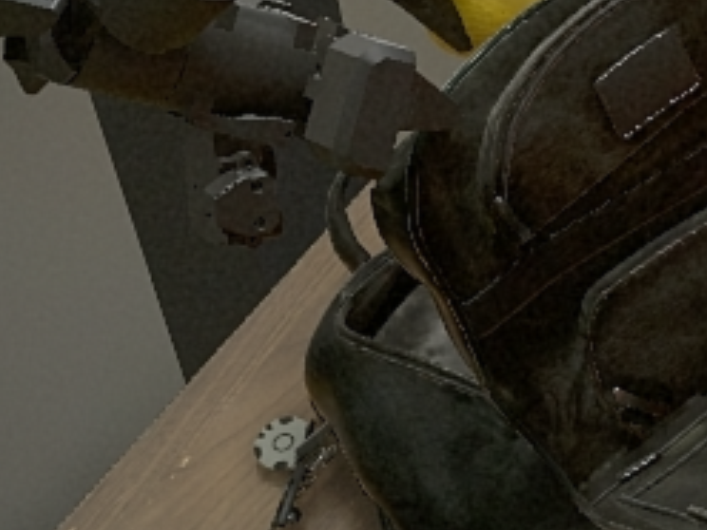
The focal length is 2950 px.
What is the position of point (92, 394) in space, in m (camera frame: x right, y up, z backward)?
(-0.251, -0.125, -2.856)

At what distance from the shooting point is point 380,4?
3.111 meters

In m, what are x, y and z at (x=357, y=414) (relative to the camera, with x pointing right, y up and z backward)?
(0.002, -0.083, -1.643)

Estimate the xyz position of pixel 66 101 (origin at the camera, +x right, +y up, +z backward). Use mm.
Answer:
(-299, 172, -3091)

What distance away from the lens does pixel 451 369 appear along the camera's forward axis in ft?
5.300

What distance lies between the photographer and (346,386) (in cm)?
165.0

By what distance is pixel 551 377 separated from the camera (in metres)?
1.520

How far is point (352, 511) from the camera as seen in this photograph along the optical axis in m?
1.693

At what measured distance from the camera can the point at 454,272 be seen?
147.5cm

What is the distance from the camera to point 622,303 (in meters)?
1.508

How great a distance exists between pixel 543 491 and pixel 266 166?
27.9cm

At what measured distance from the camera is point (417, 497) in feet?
5.294

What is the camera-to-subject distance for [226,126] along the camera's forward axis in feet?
4.510
